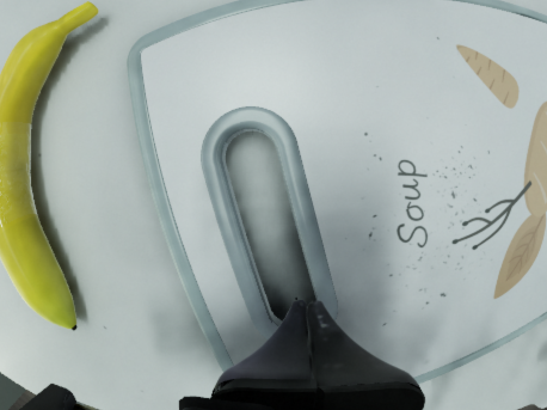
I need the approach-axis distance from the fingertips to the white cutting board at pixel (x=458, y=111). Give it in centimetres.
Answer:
Roughly 0.9 cm.
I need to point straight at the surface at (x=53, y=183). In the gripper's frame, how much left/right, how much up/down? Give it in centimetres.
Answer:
The sideways and vertical offset from the gripper's axis to the surface at (x=53, y=183) is 14.6 cm left and 7.2 cm up.
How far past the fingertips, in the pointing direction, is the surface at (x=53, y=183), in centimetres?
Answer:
Roughly 0.7 cm.
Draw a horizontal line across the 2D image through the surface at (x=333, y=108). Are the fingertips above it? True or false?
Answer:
False.
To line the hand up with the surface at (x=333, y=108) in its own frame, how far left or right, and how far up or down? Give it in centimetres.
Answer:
The alignment correction needed for the surface at (x=333, y=108) in the gripper's own frame is 1.5 cm right and 9.3 cm up.
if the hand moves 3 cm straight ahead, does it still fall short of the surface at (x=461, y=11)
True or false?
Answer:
False.
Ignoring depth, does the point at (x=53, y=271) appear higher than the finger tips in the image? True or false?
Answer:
True.
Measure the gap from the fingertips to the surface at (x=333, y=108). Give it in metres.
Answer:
The fingertips are 0.094 m from the surface at (x=333, y=108).
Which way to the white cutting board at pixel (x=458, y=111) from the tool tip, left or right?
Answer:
Confirmed: right.
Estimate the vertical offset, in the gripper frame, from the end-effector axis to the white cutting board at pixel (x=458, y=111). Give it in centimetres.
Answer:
The up/down move of the end effector in its own frame that lines it up with the white cutting board at pixel (x=458, y=111) is 9.8 cm up.
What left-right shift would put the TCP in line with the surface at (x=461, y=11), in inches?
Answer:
3.4 in right.
